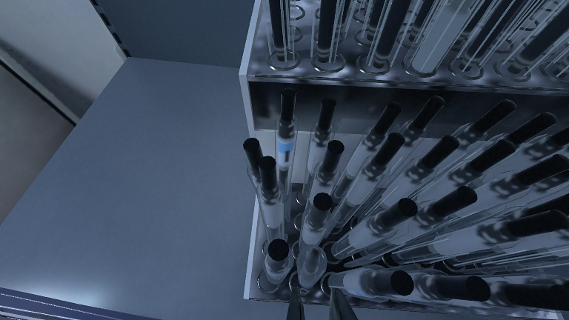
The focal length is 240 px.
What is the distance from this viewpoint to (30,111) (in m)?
0.568

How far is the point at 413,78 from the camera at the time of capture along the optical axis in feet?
0.315

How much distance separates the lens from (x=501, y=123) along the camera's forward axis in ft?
0.373

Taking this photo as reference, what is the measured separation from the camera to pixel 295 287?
10.7cm

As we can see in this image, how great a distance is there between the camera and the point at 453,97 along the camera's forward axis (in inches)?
4.02

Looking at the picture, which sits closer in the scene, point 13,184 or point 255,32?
point 255,32

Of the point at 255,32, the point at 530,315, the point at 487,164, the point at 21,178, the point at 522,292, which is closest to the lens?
the point at 522,292

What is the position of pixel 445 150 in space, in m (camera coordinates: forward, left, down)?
(0.079, -0.054, -0.003)

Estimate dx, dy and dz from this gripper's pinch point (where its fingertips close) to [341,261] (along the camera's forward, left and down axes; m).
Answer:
(0.040, -0.023, 0.000)

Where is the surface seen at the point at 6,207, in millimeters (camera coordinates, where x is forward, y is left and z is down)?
(549, 646, 111)

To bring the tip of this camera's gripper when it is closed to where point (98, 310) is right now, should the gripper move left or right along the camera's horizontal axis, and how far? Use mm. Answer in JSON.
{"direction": "left", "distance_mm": 157}

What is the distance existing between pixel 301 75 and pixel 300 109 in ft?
0.066

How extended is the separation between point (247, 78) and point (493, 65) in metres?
0.104

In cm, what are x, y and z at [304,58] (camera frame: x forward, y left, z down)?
(10.2, -0.8, -4.3)

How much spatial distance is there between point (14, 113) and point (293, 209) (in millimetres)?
735

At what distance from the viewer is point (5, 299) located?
187mm

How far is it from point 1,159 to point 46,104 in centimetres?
16.2

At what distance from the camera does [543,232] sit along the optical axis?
0.069m

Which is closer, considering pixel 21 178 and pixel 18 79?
pixel 18 79

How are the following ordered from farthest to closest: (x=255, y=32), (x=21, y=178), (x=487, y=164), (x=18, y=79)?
(x=21, y=178)
(x=18, y=79)
(x=255, y=32)
(x=487, y=164)

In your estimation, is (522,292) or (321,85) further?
(321,85)

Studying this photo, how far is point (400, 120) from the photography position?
116 mm

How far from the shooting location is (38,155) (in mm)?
603

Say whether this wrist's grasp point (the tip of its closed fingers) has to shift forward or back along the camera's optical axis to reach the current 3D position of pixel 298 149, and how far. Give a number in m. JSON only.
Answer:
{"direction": "forward", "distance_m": 0.031}

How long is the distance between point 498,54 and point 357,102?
0.065m

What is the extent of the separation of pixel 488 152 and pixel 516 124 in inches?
2.14

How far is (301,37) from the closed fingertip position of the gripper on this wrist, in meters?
0.120
